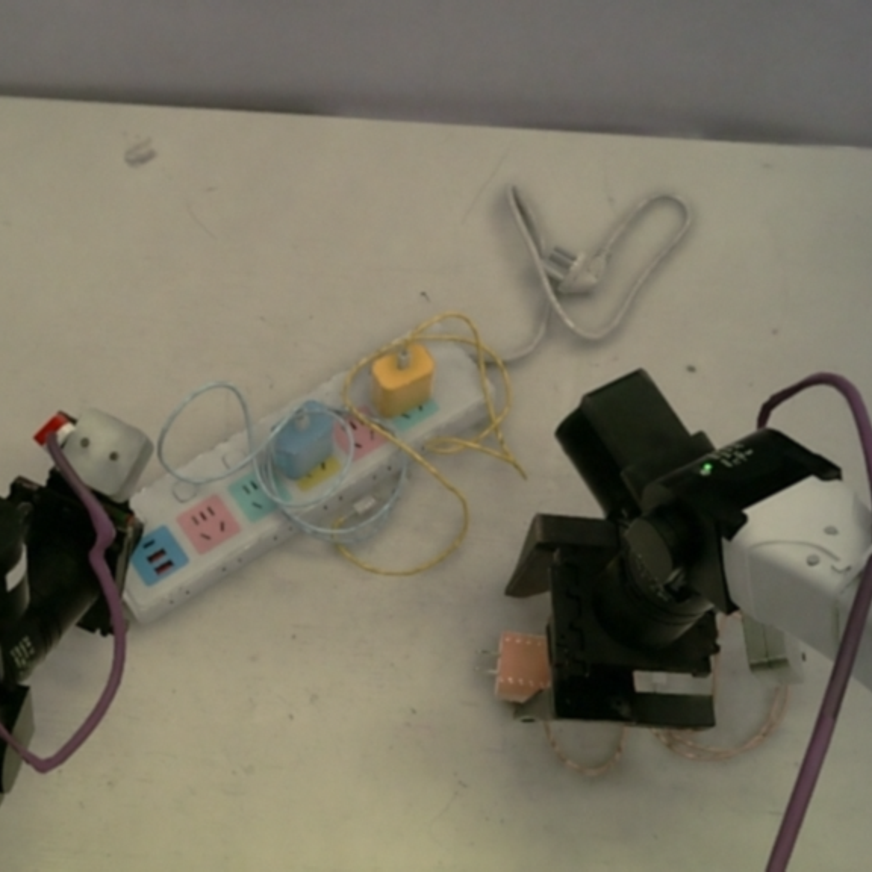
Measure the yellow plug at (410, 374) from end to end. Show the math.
Physical size: about 5.3 cm
Endpoints: (370, 395), (434, 363)
Apparent size = sqrt((434 - 370)^2 + (395 - 363)^2) = 72 px
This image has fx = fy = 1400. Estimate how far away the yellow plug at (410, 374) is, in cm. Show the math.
Depth = focal length * physical size / apparent size = 1400 * 5.3 / 72 = 103.1 cm
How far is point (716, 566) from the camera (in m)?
0.656
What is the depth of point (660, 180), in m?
1.131
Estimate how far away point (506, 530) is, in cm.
99.1
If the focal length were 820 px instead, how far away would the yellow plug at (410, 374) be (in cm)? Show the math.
Depth = focal length * physical size / apparent size = 820 * 5.3 / 72 = 60.4 cm
